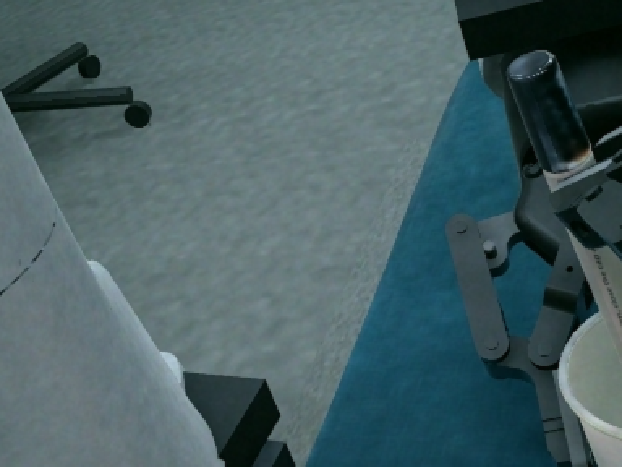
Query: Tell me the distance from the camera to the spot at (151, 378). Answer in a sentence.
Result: From the lens, the spot at (151, 378) is about 46.8 cm away.
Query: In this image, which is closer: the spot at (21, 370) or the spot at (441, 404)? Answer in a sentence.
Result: When the spot at (21, 370) and the spot at (441, 404) are compared by distance to the camera, the closer is the spot at (21, 370).
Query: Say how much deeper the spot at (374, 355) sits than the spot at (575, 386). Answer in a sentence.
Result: Taking the spot at (575, 386) as the reference, the spot at (374, 355) is farther away by 15.9 cm.
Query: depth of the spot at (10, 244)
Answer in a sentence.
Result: The camera sees the spot at (10, 244) at a depth of 39.1 cm.
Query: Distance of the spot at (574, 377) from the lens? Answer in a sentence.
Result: In camera coordinates, the spot at (574, 377) has a depth of 39.3 cm.
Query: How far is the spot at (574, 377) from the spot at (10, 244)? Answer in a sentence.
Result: Measured point to point, the spot at (574, 377) and the spot at (10, 244) are 19.5 cm apart.
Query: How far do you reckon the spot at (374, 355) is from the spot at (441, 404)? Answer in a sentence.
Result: The Euclidean distance from the spot at (374, 355) to the spot at (441, 404) measures 5.1 cm.
